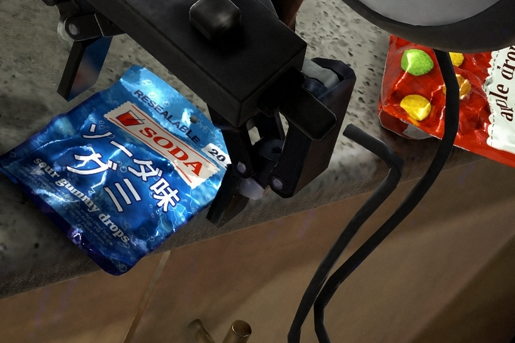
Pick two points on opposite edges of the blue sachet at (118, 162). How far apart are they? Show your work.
True size ≈ 7.8 cm
Edges: (73, 107), (174, 232)
Size in pixels = √((174 - 73)² + (232 - 107)²) = 161 px
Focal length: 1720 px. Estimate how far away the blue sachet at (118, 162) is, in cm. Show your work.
Depth = focal length · true size / size in pixels = 1720 · 7.8 / 161 = 83.3 cm
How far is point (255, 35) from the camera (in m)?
0.60
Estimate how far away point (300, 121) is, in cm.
60.1
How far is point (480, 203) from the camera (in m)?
1.06
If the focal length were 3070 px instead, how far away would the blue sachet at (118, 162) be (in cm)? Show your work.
Depth = focal length · true size / size in pixels = 3070 · 7.8 / 161 = 148.7 cm
